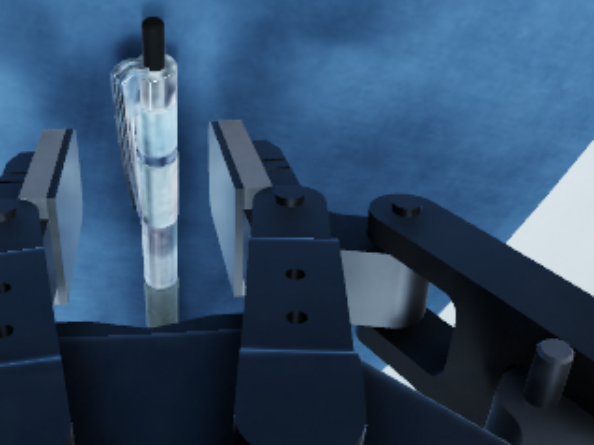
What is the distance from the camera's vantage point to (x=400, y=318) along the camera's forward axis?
119mm

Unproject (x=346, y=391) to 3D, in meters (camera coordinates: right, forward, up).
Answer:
(0.005, 0.067, -0.016)

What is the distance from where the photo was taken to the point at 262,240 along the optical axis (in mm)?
96

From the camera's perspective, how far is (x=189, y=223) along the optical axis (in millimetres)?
200

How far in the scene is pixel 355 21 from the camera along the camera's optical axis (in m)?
0.157

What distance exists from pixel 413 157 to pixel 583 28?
57 millimetres

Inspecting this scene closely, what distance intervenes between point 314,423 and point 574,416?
41 mm

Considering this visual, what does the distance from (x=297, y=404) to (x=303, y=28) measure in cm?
10.8

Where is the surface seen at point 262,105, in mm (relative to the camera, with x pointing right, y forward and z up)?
(-8, 171, 28)

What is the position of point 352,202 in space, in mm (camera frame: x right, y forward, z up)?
(16, 206, 5)

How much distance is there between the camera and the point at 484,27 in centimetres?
16.5

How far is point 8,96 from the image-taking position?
0.153m

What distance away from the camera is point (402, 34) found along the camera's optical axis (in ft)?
0.531

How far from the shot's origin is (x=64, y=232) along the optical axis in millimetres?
127

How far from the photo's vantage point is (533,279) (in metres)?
0.099
